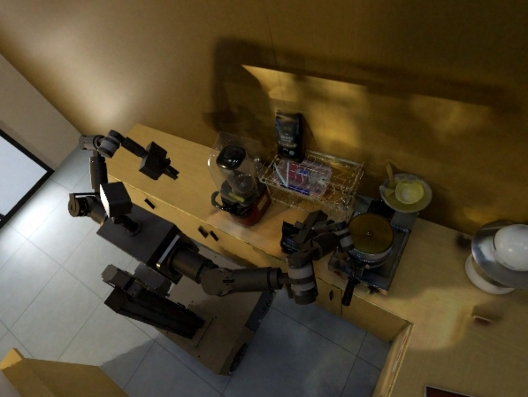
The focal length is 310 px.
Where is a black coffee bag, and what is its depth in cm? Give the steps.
Location: (291, 134)
Endpoints: (288, 114), (292, 162)
Apparent size = sqrt((292 - 288)^2 + (162 - 114)^2) = 48 px
True size ≈ 22.4 cm
Depth = focal length * true size / apparent size = 310 * 22.4 / 48 = 144.7 cm
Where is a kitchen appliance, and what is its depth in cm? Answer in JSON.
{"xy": [499, 280], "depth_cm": 106.4}
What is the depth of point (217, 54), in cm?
126.4
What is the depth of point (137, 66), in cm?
166.9
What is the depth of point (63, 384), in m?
1.67
